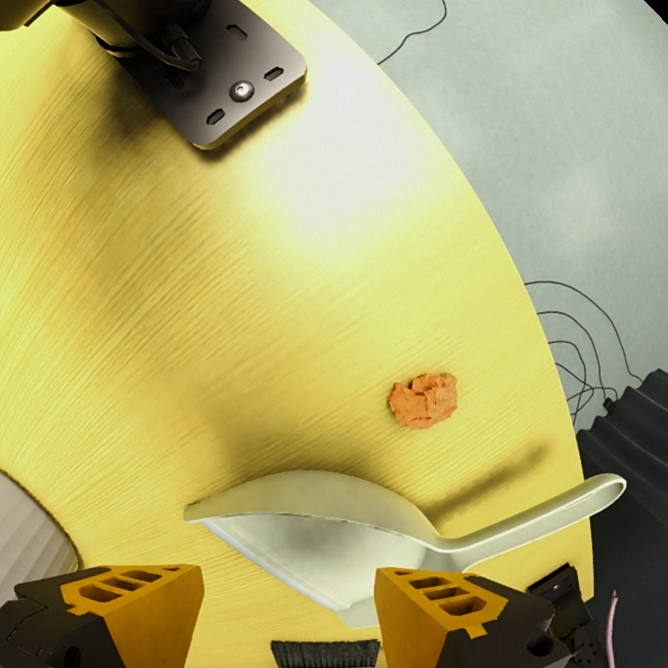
Input: depth of the spot at pixel (627,545)
Options: 341 mm | 580 mm | 200 mm
Output: 580 mm
Input: Estimate, in the real 3D scene, the distance from the spot at pixel (627,545) to the small white broom located at (301,658).
Options: 2187 mm | 452 mm | 994 mm
Output: 994 mm
Input: Less than 120 mm between the lens and the small white broom located at (301,658)?
Options: Yes | No
Output: No
Input: How far apart are the spot at pixel (309,167) and the orange crumpled paper located at (437,399) in real space, point to point?
Options: 523 mm | 139 mm | 72 mm | 270 mm
Output: 139 mm
Input: What's the range from the camera to the orange crumpled paper located at (437,399)?
Options: 286 mm | 171 mm
Output: 171 mm
Input: depth of the spot at pixel (309,167)
Options: 578 mm | 160 mm | 304 mm
Output: 160 mm
